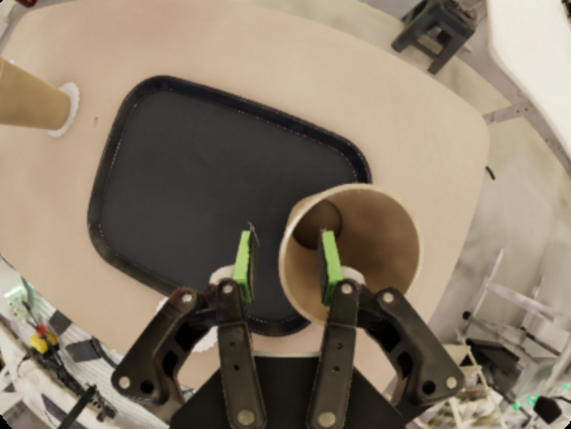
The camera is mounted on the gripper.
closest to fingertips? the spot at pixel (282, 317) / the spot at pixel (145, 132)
spot at pixel (282, 317)
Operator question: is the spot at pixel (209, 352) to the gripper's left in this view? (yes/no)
Yes
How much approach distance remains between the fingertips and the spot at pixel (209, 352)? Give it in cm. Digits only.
2.0
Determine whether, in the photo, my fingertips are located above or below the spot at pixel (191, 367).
Above
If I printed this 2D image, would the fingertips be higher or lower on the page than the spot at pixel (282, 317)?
Higher
